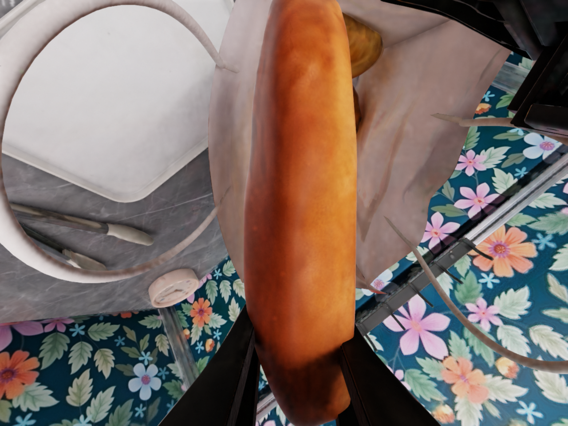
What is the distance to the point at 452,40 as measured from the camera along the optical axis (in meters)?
0.15

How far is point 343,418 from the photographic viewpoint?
7.6cm

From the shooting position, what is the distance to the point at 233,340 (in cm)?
7.1

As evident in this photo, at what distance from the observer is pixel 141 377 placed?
1.924 ft

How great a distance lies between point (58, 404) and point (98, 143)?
0.53 m

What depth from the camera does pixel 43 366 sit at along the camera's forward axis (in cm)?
46.3

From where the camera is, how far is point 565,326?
42.8 cm

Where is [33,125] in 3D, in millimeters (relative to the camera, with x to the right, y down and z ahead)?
(-278, -97, 249)

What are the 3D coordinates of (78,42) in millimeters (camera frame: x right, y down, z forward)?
(-206, -171, 226)

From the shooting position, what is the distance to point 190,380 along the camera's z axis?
2.131ft

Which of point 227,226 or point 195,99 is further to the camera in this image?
point 195,99

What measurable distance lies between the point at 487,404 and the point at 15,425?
2.824 ft

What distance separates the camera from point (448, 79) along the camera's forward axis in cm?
14.9

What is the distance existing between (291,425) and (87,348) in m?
0.53

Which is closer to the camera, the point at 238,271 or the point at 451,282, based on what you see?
the point at 238,271

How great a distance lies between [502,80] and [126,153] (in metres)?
0.87

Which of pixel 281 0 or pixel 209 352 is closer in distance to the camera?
pixel 281 0
